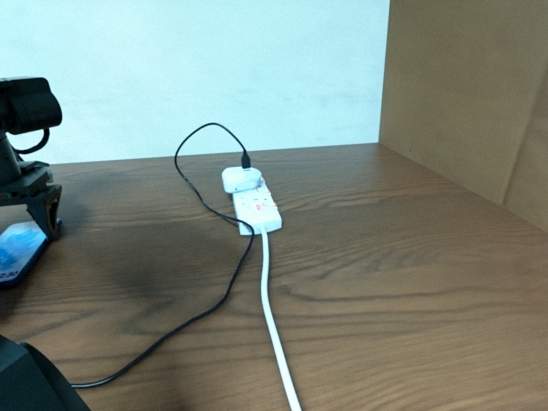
[request] Let me know the depth of the black charger cable at (150, 349).
[reply] About 30.4 cm
[request] Quick check: how far is the white charger at (238, 177) from the black charger cable at (150, 349)?
[reply] About 31.5 cm
[request] distance from camera to the white charger at (238, 177)?
[reply] About 55.0 cm
